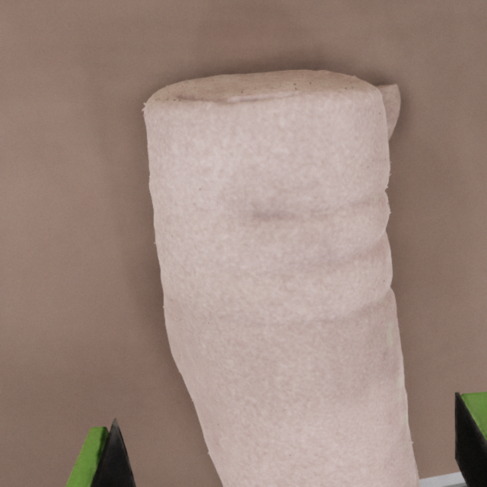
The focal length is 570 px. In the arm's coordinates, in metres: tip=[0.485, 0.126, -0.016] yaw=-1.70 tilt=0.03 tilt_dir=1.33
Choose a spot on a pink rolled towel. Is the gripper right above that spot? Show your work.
Pink rolled towel: at (264, 259)
Going straight down, the gripper lands at: (286, 339)
Offset right in the picture ~ -0.004 m
Offset up in the picture ~ 0.031 m
Picture right, in the arm's axes = (cos(yaw), sin(yaw)) = (cos(-1.70), sin(-1.70)) = (-0.129, -0.992)
Picture up, in the arm's axes = (-sin(yaw), cos(yaw)) = (0.992, -0.129)
Move = offset right * picture right + offset up * picture up = -0.004 * (-0.129, -0.992) + 0.031 * (0.992, -0.129) = (0.031, 0.000) m
Target = tip + move = (0.485, 0.126) + (0.031, 0.000) = (0.516, 0.126) m
Length of the move = sqrt(0.031**2 + 0.000**2) = 0.031 m
Lined up (within 0.02 m)? 0.031 >= 0.02, so no
